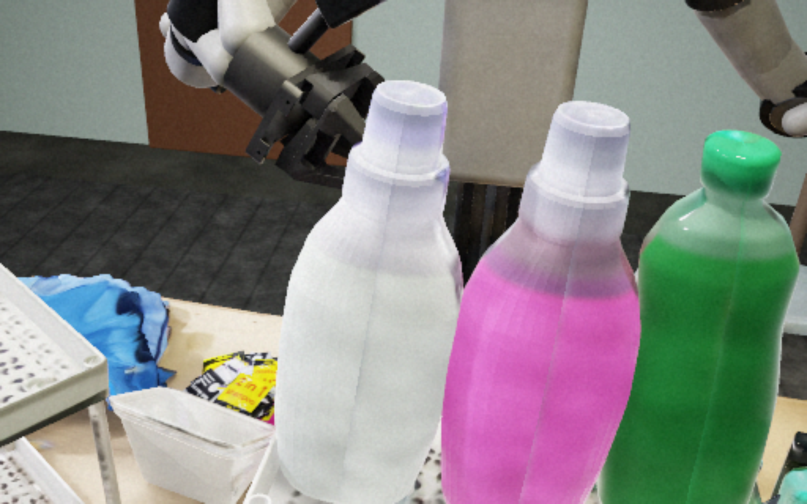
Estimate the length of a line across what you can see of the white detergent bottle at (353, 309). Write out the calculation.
True size: about 8.9 cm
Opposite edges: (287, 298), (455, 328)
Apparent size = sqrt((455 - 287)^2 + (328 - 298)^2) = 171 px
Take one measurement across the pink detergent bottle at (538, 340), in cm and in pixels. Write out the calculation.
True size: about 9.2 cm
Opposite edges: (457, 325), (636, 360)
Apparent size = sqrt((636 - 457)^2 + (360 - 325)^2) = 182 px
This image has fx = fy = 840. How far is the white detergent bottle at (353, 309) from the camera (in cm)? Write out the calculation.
Depth = focal length * true size / apparent size = 840 * 8.9 / 171 = 43.7 cm
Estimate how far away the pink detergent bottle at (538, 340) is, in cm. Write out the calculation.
Depth = focal length * true size / apparent size = 840 * 9.2 / 182 = 42.5 cm
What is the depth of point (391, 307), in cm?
41.7
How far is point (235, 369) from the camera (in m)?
0.980
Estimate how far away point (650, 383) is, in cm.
43.5
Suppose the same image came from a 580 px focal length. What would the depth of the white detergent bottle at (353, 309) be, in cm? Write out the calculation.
Depth = focal length * true size / apparent size = 580 * 8.9 / 171 = 30.2 cm
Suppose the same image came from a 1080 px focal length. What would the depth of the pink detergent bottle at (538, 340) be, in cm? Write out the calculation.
Depth = focal length * true size / apparent size = 1080 * 9.2 / 182 = 54.6 cm
